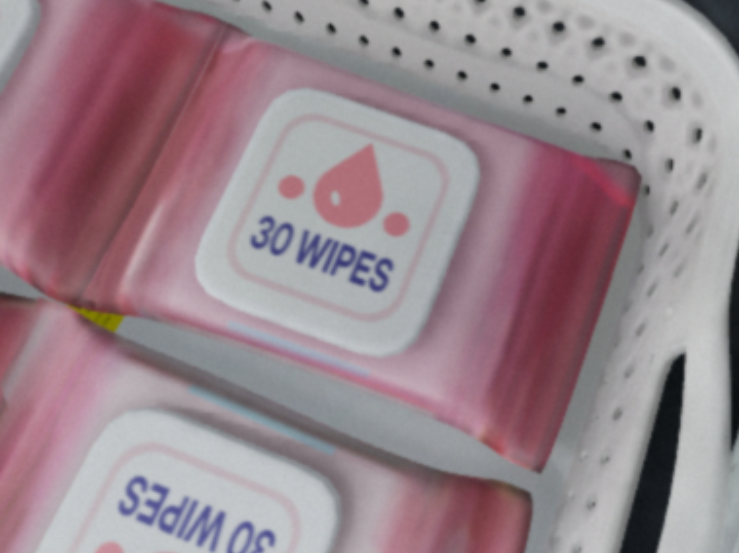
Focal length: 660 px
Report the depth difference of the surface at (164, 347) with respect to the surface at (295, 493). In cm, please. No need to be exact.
4 cm behind.

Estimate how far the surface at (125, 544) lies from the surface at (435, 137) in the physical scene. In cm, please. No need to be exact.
About 13 cm, straight-line.

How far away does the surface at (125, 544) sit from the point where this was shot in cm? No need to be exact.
I'd estimate 18 cm.

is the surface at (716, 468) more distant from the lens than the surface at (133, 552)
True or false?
False.

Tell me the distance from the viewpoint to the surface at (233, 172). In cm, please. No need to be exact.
20 cm, roughly.

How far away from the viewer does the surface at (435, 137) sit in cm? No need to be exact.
Estimated at 19 cm.

